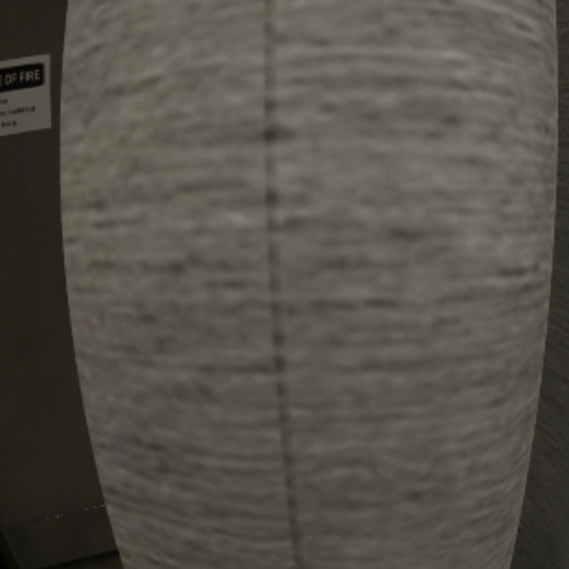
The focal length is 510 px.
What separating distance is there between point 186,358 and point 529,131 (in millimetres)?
56

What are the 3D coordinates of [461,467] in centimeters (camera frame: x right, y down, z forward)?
(2.5, 2.6, 6.7)

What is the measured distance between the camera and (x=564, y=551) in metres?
0.140

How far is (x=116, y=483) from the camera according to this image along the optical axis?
7.9 centimetres

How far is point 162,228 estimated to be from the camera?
6.6 cm

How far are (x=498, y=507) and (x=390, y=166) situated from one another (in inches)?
2.21

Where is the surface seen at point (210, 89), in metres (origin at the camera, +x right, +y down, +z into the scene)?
(-0.010, -0.024, 0.061)

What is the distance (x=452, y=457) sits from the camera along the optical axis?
6.6 cm

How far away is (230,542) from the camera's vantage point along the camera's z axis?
71mm

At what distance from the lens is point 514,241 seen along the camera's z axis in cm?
6.4

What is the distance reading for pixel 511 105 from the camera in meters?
0.060

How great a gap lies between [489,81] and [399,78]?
1.2 cm

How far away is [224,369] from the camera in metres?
0.066

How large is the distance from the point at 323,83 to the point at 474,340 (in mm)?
38

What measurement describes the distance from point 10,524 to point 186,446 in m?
1.877

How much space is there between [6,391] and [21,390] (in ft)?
0.162

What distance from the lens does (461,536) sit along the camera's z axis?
70 mm

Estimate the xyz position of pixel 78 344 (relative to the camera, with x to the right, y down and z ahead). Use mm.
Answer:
(-33, 9, 77)
